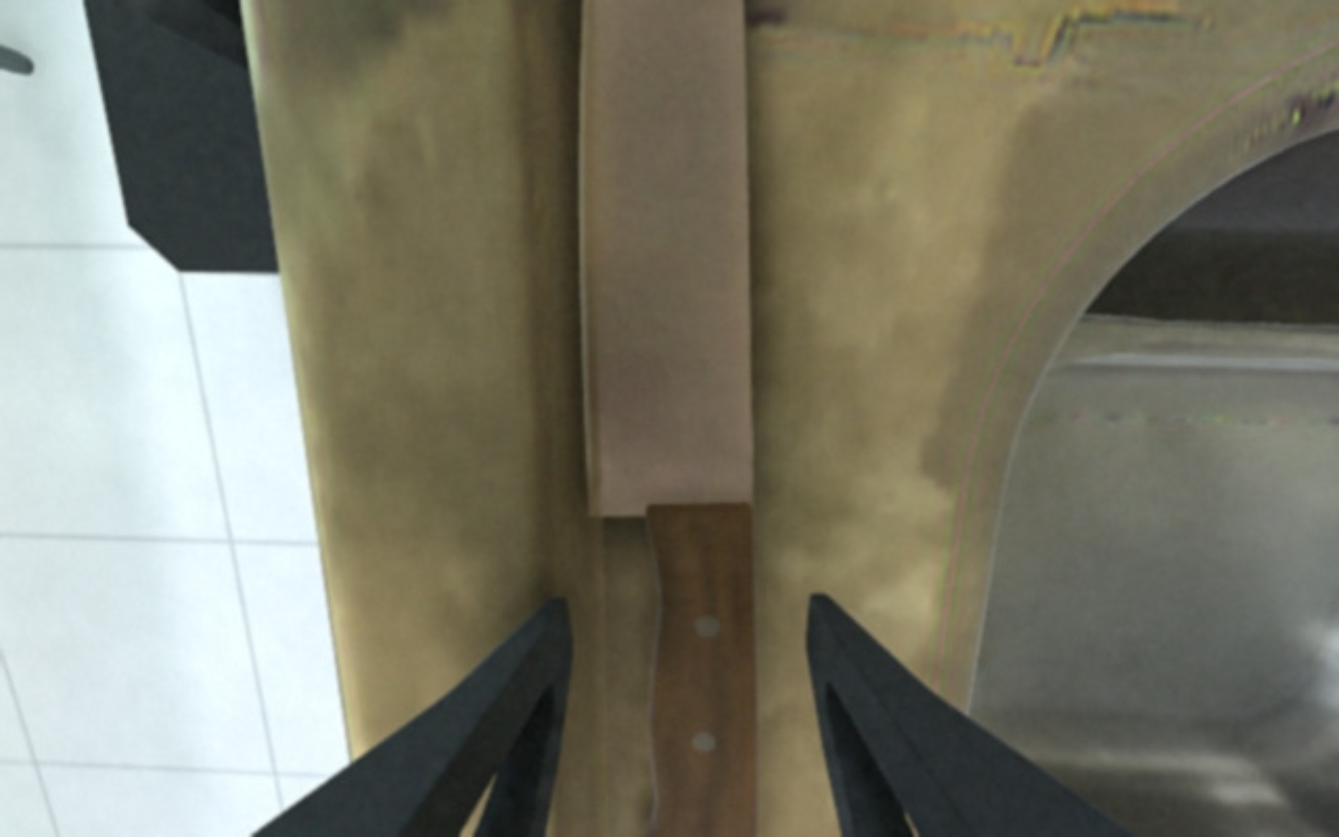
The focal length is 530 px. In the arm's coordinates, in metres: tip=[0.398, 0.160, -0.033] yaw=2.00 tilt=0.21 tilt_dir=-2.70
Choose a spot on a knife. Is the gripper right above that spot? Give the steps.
Knife: pixel (674, 214)
Going straight down, the gripper lands at: (688, 578)
Error right in the image ≈ -0.001 m
Error up in the image ≈ 0.075 m
Image right, in the arm's axes = (cos(yaw), sin(yaw)) = (cos(2.00), sin(2.00)) = (-0.416, 0.909)
Image up, in the arm's axes = (-sin(yaw), cos(yaw)) = (-0.909, -0.416)
Move = error right · image right + error up · image up = -0.001 · (-0.416, 0.909) + 0.075 · (-0.909, -0.416) = (-0.068, -0.032) m
Target = tip + move = (0.398, 0.160) + (-0.068, -0.032) = (0.330, 0.128) m
Length of the move = √((-0.068)² + (-0.032)²) = 0.075 m
Lined up (within 0.02 m)? 0.075 ≥ 0.02, so no
